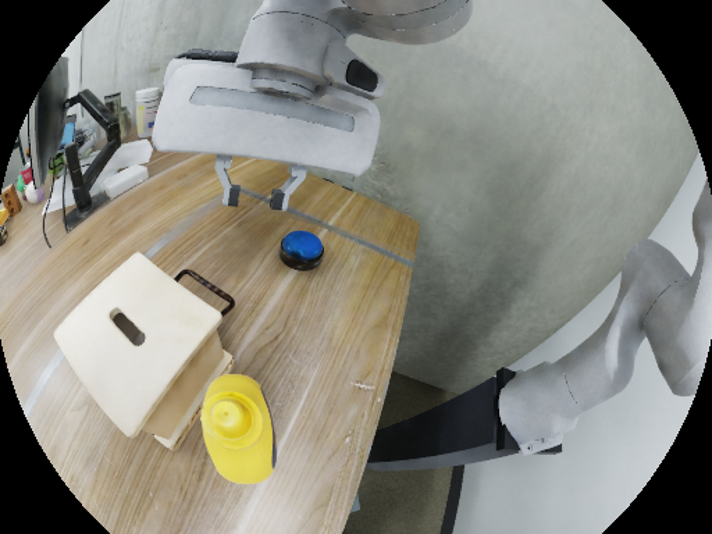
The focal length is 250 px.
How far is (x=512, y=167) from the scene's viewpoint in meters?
0.56

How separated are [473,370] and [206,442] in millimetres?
1305

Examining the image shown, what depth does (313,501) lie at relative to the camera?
0.663 ft

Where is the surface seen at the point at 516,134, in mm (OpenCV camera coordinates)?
(422, -349, 497)

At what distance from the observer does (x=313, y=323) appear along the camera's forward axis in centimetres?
38.6

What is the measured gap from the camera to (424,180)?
664 mm

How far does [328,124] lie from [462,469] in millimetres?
1464

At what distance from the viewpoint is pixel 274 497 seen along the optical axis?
19.2 cm

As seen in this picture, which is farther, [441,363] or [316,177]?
[441,363]

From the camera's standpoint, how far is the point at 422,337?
3.513 feet

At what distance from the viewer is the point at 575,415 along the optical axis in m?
0.23

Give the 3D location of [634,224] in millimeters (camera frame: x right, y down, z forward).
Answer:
(952, -145, 457)

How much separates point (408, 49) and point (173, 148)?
613mm

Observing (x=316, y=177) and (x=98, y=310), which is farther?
(x=316, y=177)

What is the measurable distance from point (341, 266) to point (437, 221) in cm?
38.8

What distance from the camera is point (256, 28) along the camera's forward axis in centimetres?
11.5

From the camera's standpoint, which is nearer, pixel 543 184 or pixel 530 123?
pixel 530 123
